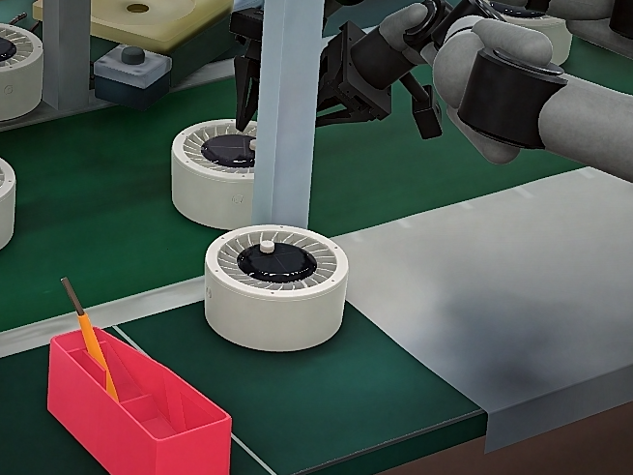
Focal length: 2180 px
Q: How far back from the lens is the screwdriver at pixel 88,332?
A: 1.97 meters.
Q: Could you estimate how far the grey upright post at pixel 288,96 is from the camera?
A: 2.16 meters.
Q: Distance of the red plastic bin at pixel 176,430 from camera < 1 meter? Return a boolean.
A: False
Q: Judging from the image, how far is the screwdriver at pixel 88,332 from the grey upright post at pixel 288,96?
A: 0.35 meters.
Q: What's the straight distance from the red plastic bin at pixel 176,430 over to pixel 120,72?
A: 0.69 meters.
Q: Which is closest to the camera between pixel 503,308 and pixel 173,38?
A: Pixel 503,308.
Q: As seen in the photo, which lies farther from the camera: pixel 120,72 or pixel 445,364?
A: Pixel 120,72.
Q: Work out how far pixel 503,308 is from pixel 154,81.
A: 0.57 meters.
